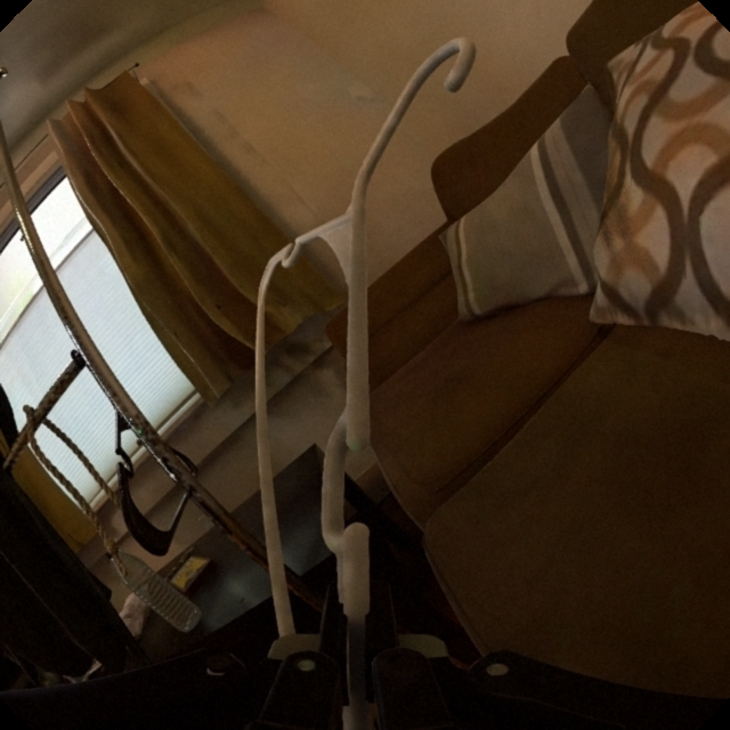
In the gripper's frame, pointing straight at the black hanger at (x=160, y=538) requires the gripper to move down.
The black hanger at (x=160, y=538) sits 20.4 centimetres from the gripper's fingertips.
